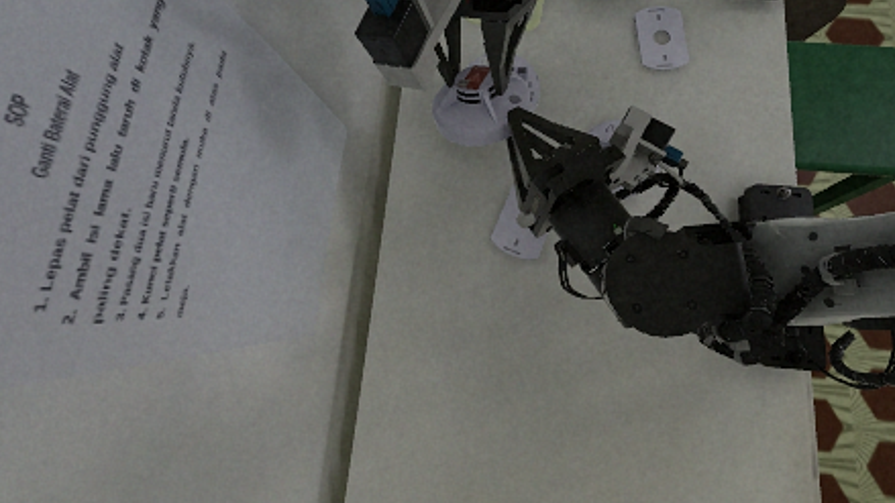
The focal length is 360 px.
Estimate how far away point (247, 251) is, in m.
0.26
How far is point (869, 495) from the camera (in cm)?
102.8
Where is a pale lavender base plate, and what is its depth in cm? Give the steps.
Location: (647, 23)
Endpoints: (638, 42), (684, 34)
Apparent size = √((684 − 638)² + (42 − 34)²) = 47 px
True size ≈ 6.2 cm
Distance from the camera = focal length × true size / apparent size = 360 × 6.2 / 47 = 47.5 cm
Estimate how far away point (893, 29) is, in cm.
129.5
